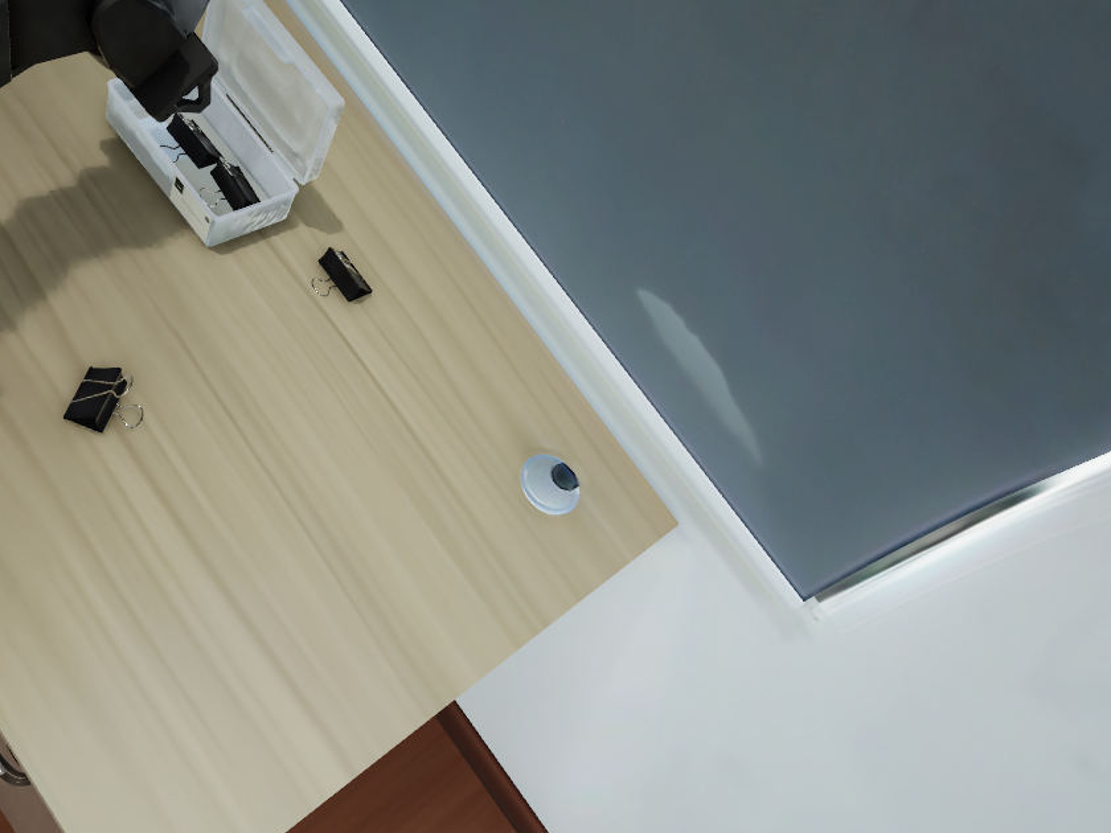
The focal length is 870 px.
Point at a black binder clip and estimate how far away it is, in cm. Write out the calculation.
Pixel: (345, 280)
Opposite edges: (320, 259), (352, 301)
Apparent span = √((352 - 320)² + (301 - 259)²) = 53 px
Physical span ≈ 5.0 cm
Distance from the camera = focal length · physical span / apparent span = 870 · 5.0 / 53 = 82.1 cm
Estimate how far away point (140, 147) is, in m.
0.770
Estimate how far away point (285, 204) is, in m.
0.801
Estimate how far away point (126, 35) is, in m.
0.596
